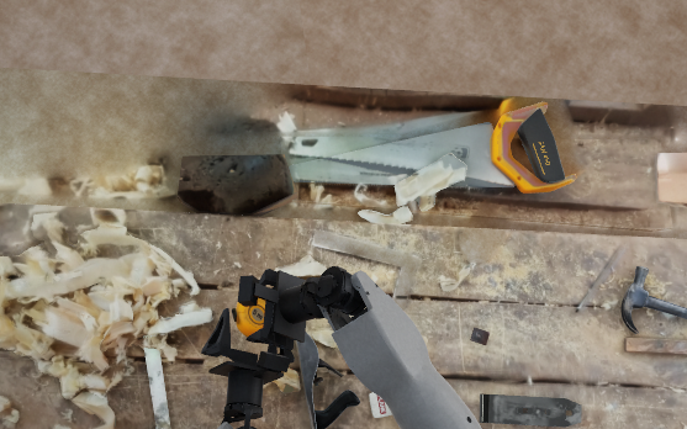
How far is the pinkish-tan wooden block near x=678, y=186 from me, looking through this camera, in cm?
273 centimetres.
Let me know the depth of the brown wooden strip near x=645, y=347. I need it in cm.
265 centimetres.
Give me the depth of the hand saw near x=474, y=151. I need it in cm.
272 centimetres.
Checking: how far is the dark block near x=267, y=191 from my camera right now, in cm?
267 centimetres.
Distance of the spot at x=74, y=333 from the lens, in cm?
257 centimetres.
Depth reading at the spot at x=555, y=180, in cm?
270 centimetres.
